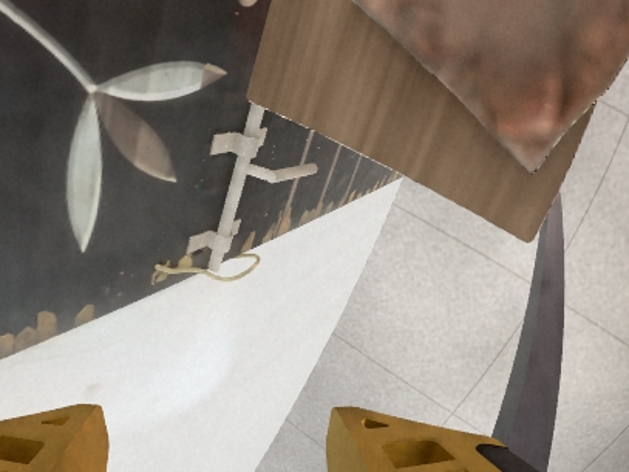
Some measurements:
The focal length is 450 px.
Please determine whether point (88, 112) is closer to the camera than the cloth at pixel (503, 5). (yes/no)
no
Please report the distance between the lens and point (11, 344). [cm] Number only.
35.7
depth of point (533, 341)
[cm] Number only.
45.2
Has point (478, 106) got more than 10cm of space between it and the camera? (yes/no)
yes
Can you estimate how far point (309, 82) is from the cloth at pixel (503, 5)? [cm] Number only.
14.6
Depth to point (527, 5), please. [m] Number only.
0.189
